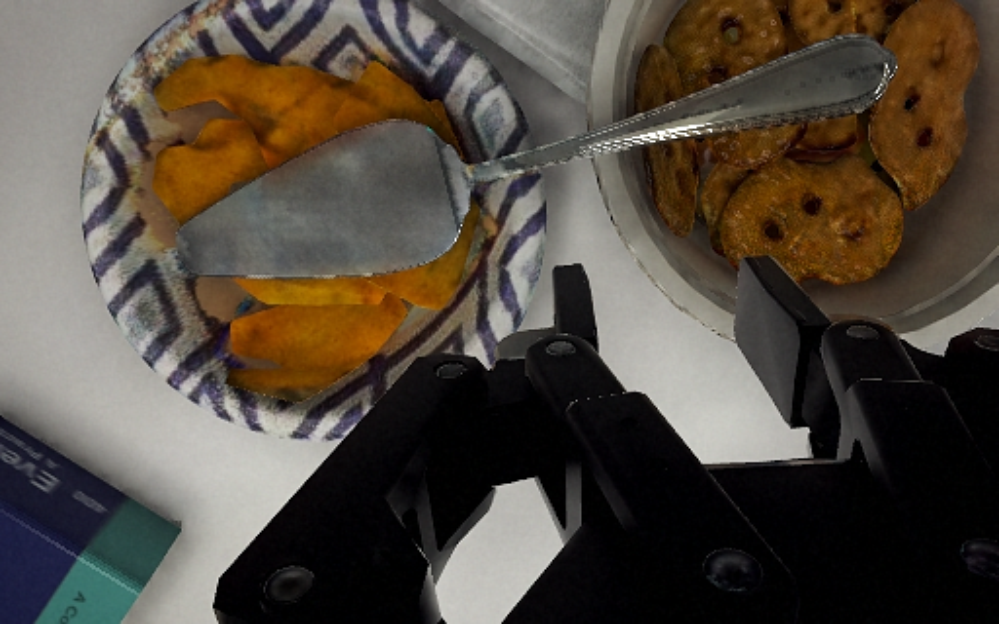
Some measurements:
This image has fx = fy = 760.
Question: how much the gripper must go left-right, up-down and front-back for touching the spot at pixel (508, 550)?
Answer: 3.2 cm to the left; 14.5 cm down; 7.3 cm forward

Question: gripper has to go right for the spot at pixel (479, 32)? (yes/no)
Answer: no

Question: Do we move right or left to line up with the silver cake server at (295, 227)?
Answer: left

Question: How far forward until the jaws are level with the silver cake server at (295, 227)?
Answer: 8.8 cm

Question: As the gripper's camera sees it, which way, up or down, to aim at the spot at pixel (479, 32)?
Answer: up

Question: how much distance between gripper fingers and the spot at pixel (607, 311)
Answer: 11.4 cm

